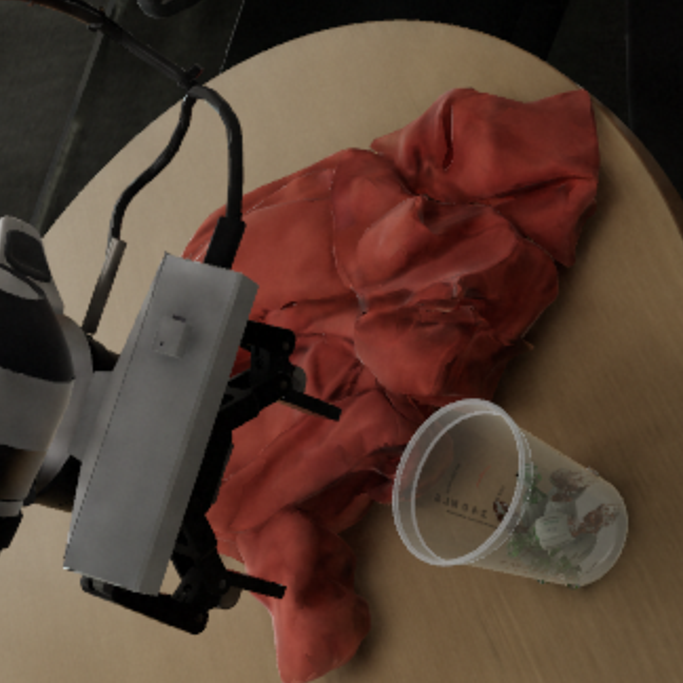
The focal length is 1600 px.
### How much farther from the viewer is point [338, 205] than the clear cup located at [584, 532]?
roughly 19.7 centimetres

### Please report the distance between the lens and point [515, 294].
roughly 98.2 centimetres

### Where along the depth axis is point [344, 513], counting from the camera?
roughly 103.5 centimetres

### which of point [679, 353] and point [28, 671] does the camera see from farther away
point [28, 671]

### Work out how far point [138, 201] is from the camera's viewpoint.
roughly 139.4 centimetres

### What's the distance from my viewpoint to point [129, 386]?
roughly 65.1 centimetres

